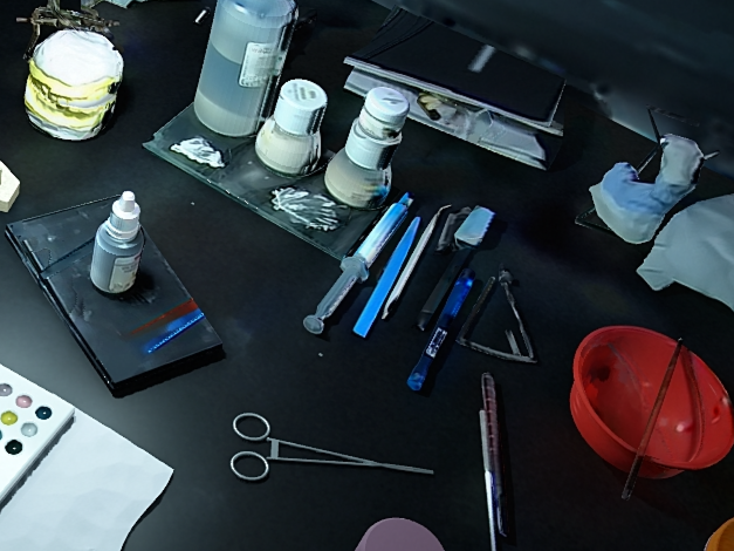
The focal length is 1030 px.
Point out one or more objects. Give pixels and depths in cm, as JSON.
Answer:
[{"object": "paper sheet", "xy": [73, 524], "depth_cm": 56.1}, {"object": "black rectangular slab", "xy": [116, 327], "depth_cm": 64.6}, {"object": "large clear liquid bottle", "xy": [249, 15], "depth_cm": 72.6}]

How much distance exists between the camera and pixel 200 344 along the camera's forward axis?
65.7 centimetres

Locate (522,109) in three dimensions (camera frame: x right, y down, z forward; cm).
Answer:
(13.4, -14.3, 89.1)

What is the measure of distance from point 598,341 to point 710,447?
0.314 feet

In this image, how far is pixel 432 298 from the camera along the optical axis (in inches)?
29.79

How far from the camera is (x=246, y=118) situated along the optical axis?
2.604ft

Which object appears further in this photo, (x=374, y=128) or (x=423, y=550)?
(x=374, y=128)

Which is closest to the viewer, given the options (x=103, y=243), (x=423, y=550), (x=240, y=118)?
(x=423, y=550)

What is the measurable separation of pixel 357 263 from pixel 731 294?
298mm

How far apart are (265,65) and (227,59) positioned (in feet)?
0.092

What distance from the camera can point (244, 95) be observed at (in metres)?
0.775

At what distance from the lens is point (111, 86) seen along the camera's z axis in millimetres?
745

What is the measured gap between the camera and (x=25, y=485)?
0.568 metres

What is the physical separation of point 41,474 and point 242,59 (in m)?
0.337

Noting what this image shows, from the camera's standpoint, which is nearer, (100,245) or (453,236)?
(100,245)

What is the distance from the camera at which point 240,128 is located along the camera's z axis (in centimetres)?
79.9

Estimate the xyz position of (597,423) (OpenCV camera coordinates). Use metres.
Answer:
(0.143, 0.092, 0.655)

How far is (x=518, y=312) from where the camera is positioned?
771 millimetres
